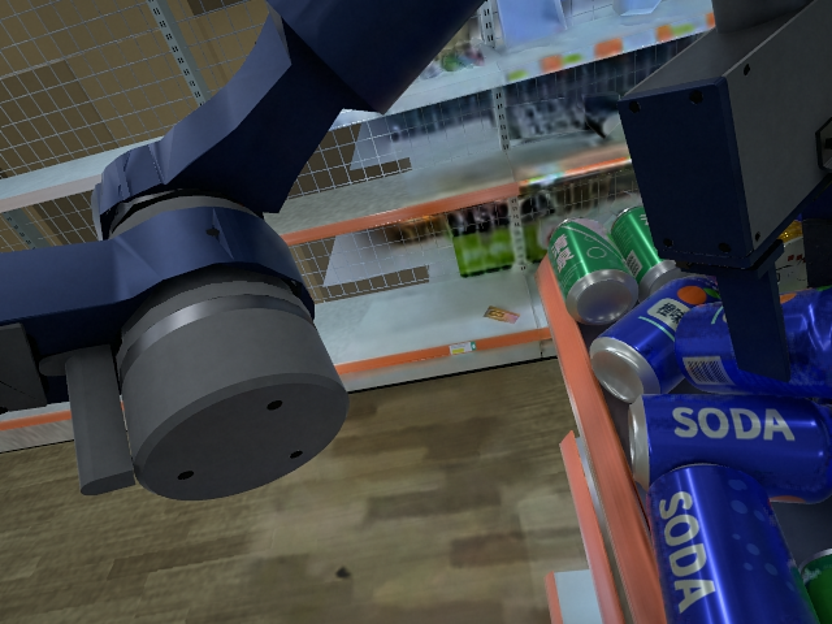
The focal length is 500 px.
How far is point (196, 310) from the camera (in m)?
0.141
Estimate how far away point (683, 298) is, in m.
0.394
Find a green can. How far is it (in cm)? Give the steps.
Position in the image: (589, 247)
Endpoints: (559, 286), (622, 254)
Size in the image = √((622 − 559)² + (286 − 254)²) = 71 px
Actual size ≈ 6.3 cm
Depth = focal length × actual size / size in the image = 500 × 6.3 / 71 = 44.4 cm
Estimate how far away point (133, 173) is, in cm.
18.3
